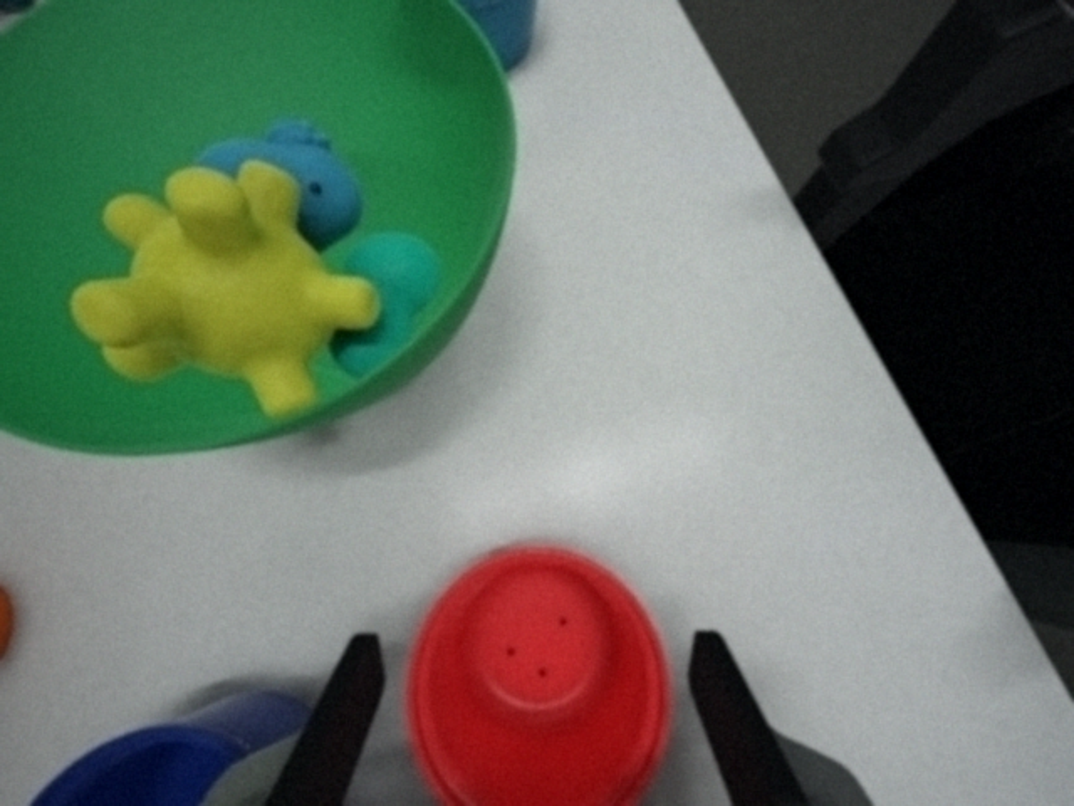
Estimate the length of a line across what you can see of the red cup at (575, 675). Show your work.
Real span ≈ 7.0 cm
Edges: (408, 675), (669, 675)
Apparent span = 669 − 408 = 261 px
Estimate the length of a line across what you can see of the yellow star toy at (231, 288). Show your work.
Real span ≈ 6.1 cm
Edges: (201, 368), (277, 168)
Apparent span = √((277 − 201)² + (368 − 168)²) = 214 px
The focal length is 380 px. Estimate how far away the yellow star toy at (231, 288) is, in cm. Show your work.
Depth = focal length × real span / apparent span = 380 × 6.1 / 214 = 10.8 cm
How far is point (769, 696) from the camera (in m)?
0.134
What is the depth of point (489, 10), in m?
0.171
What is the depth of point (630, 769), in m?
0.099
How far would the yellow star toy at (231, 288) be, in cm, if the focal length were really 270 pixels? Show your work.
Depth = focal length × real span / apparent span = 270 × 6.1 / 214 = 7.7 cm
